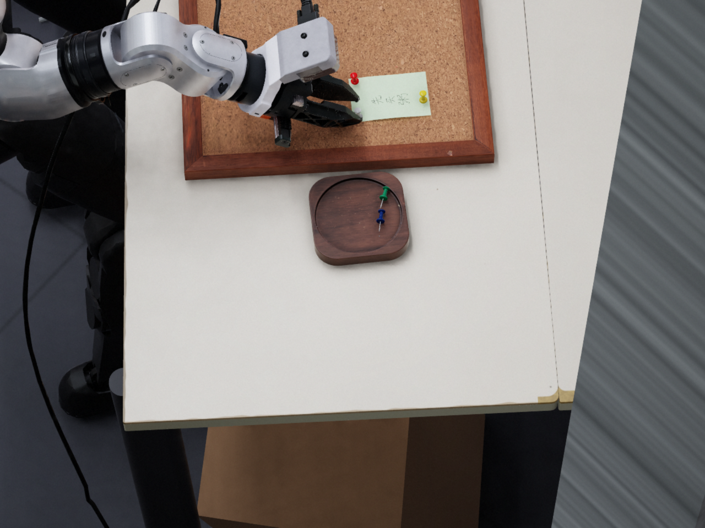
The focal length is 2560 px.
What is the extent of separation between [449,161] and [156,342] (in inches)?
13.23

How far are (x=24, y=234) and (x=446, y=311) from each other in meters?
1.07

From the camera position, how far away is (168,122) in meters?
2.50

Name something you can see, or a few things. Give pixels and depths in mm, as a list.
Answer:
- brown tray (335, 222): 2427 mm

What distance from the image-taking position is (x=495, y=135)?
8.160 feet

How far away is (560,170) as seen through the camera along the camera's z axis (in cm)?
246.7

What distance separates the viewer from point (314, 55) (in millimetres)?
2351

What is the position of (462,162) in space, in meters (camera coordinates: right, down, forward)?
(0.106, -0.098, 2.466)

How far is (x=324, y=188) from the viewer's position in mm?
2442

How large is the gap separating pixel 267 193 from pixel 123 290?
52.5 cm

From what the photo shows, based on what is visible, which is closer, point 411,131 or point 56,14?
point 411,131

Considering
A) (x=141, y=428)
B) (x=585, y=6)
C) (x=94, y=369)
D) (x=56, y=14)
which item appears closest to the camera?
(x=141, y=428)

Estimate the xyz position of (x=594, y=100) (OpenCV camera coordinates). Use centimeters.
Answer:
(23.7, -16.1, 250.6)

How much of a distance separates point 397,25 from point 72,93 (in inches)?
14.40

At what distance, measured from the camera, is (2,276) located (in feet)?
10.82

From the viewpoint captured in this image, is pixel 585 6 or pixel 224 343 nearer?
pixel 224 343

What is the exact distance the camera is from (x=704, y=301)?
3.309 feet

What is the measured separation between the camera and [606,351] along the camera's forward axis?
1.11m
